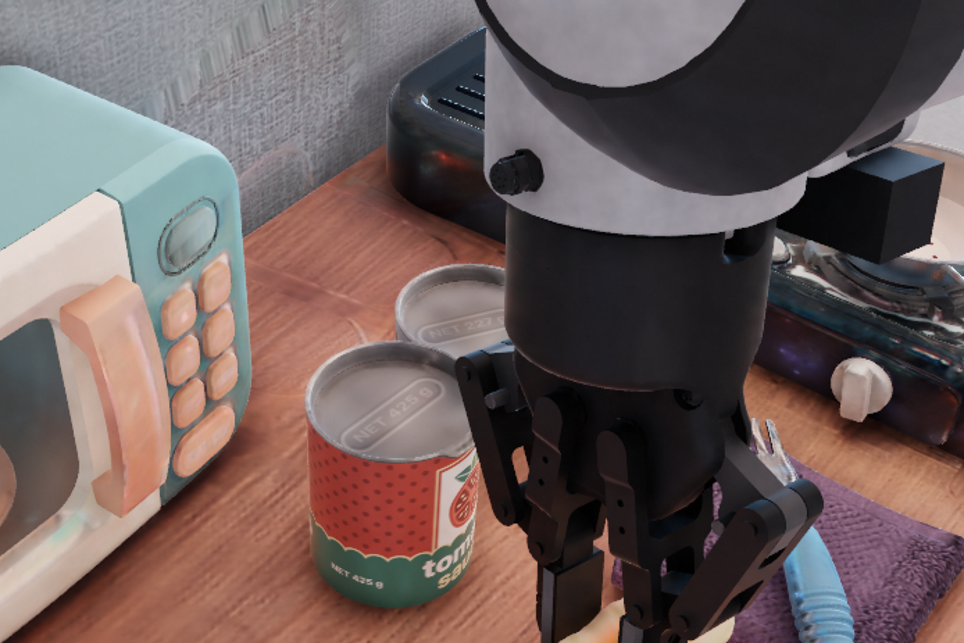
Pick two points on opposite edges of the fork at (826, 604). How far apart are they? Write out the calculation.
Physical size ≈ 2.2 cm
Opposite edges: (793, 616), (845, 598)
Apparent size = √((845 - 793)² + (616 - 598)²) = 55 px
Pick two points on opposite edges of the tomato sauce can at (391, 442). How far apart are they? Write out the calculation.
Physical size ≈ 10.3 cm
Opposite edges: (388, 340), (398, 608)
Apparent size = √((398 - 388)² + (608 - 340)²) = 268 px
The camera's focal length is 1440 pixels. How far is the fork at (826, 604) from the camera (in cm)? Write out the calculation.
Distance from the camera = focal length · physical size / apparent size = 1440 · 2.2 / 55 = 57.6 cm
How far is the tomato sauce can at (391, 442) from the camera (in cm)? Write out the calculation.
Distance from the camera = focal length · physical size / apparent size = 1440 · 10.3 / 268 = 55.3 cm
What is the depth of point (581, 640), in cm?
47.7
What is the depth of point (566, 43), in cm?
23.0
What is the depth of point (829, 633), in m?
0.526
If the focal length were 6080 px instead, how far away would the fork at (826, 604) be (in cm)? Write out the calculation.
Distance from the camera = focal length · physical size / apparent size = 6080 · 2.2 / 55 = 243.2 cm
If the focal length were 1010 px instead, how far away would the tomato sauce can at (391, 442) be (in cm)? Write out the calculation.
Distance from the camera = focal length · physical size / apparent size = 1010 · 10.3 / 268 = 38.8 cm
